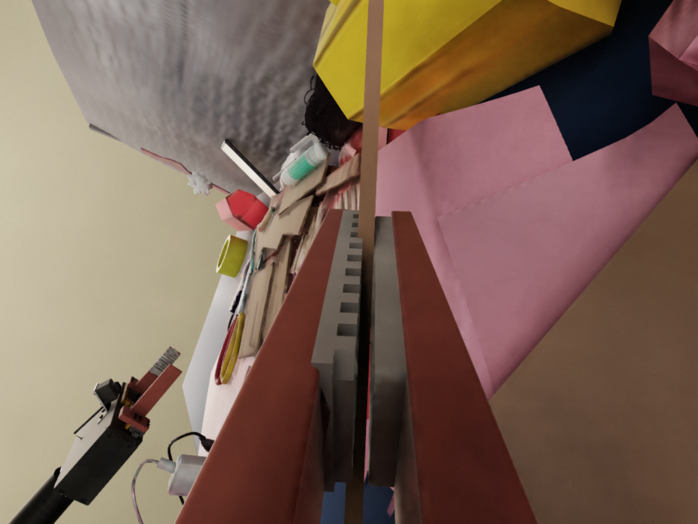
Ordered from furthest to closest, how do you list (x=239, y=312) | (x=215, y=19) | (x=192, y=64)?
(x=239, y=312)
(x=192, y=64)
(x=215, y=19)

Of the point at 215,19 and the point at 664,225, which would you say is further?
the point at 215,19

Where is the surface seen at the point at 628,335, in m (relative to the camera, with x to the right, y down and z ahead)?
(0.095, 0.025, 0.128)

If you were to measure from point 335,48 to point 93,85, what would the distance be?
0.709 metres

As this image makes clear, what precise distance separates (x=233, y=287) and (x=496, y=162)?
0.868 metres

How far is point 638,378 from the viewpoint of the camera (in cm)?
12.3

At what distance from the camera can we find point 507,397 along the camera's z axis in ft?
0.538

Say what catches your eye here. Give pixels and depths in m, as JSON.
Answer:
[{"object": "white cable", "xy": [165, 464], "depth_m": 0.424}, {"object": "thin white bar", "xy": [242, 159], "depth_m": 0.760}, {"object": "red paper polyhedron", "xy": [246, 215], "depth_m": 0.832}]

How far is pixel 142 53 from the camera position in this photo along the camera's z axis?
0.593m

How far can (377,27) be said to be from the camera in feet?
0.206

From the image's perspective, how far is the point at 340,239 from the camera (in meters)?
0.058

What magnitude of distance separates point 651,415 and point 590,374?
2.1 cm

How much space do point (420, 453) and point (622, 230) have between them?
14.8cm

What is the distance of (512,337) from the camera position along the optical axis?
0.170 metres

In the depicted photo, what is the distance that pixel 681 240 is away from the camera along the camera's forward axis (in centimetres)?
11.9

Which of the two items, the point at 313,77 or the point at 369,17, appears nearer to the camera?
the point at 369,17

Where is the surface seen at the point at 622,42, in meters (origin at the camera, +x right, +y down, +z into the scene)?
(0.148, -0.119, 0.204)

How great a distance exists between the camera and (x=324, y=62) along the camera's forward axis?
30.3 centimetres
